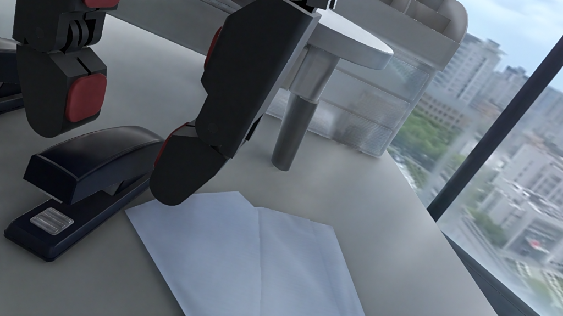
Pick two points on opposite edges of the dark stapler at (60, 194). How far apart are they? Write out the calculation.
Physical span ≈ 10.4 cm
Opposite edges: (4, 237), (147, 129)
Apparent span = √((147 - 4)² + (237 - 129)²) = 179 px
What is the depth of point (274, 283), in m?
0.273
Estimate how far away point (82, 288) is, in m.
0.210
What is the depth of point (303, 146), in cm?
50.8
